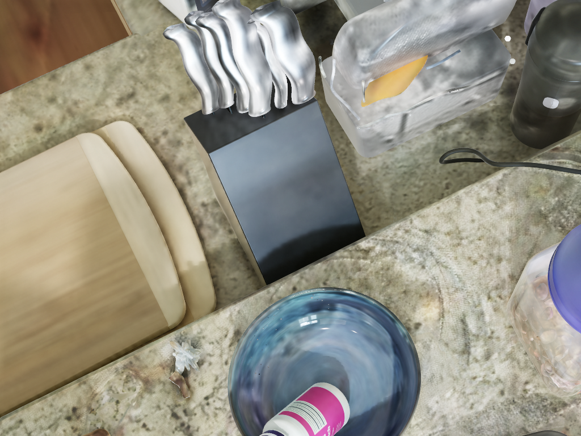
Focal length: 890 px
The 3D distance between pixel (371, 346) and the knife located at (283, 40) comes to 12.9 inches.
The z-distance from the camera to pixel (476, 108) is 46.4 inches.
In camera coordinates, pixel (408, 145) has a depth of 45.8 inches.
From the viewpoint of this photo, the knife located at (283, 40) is 35.9 inches away.
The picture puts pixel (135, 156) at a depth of 46.0 inches.
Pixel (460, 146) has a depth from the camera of 45.6 inches.
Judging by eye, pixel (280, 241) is 39.9 inches from the camera.
